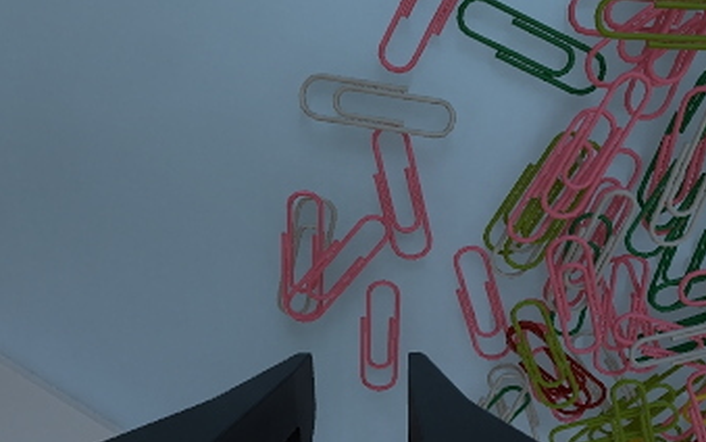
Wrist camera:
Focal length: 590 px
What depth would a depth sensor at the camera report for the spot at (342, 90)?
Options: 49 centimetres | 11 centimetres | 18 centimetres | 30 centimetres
11 centimetres
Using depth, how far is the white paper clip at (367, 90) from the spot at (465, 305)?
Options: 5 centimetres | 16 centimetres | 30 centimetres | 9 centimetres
5 centimetres
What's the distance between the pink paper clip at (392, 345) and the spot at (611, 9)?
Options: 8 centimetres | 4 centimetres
8 centimetres
